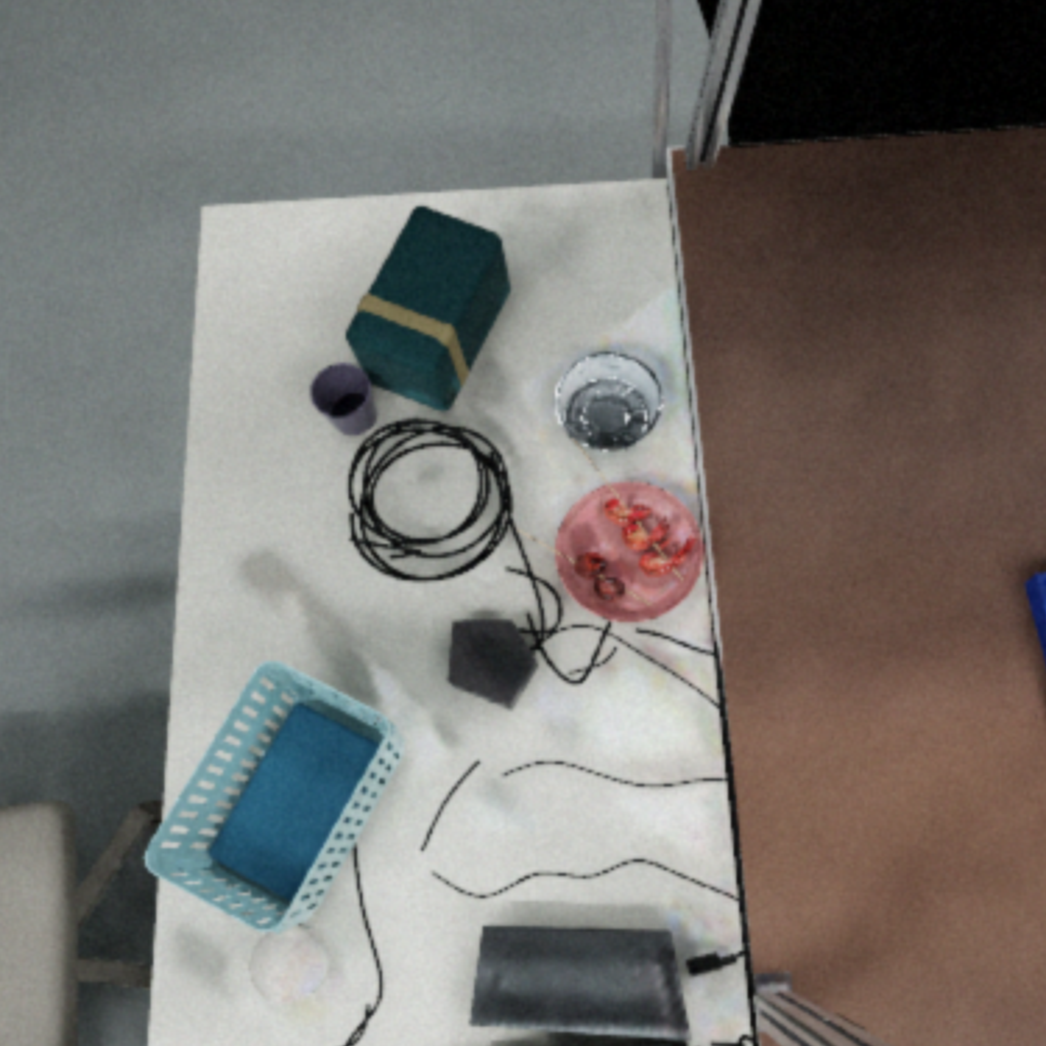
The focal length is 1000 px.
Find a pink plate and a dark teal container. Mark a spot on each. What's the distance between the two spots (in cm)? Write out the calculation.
Pink plate: pixel (665, 595), depth ≈ 130.0 cm
Dark teal container: pixel (428, 297), depth ≈ 127.7 cm
Offset in the image plane ≈ 48.8 cm
Depth offset = 130.0 - 127.7 = 2.3 cm
Total distance = sqrt(offset in the image plane^2 + depth offset^2) = sqrt(48.8^2 + 2.3^2) = 48.9 cm
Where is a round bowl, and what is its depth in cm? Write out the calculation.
Pixel: (609, 419)
Opposite edges: (569, 440), (643, 365)
Apparent size = sqrt((643 - 569)^2 + (440 - 365)^2) = 105 px
Real size ≈ 14.9 cm
Depth = focal length * real size / apparent size = 1000 * 14.9 / 105 = 141.9 cm
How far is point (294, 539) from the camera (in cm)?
133.3
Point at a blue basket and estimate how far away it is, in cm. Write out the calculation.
Pixel: (174, 857)
Opposite edges: (216, 908), (337, 691)
Apparent size = sqrt((337 - 216)^2 + (908 - 691)^2) = 248 px
Real size ≈ 27.4 cm
Depth = focal length * real size / apparent size = 1000 * 27.4 / 248 = 110.5 cm
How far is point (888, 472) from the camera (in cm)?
134.3
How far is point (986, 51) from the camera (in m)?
1.351
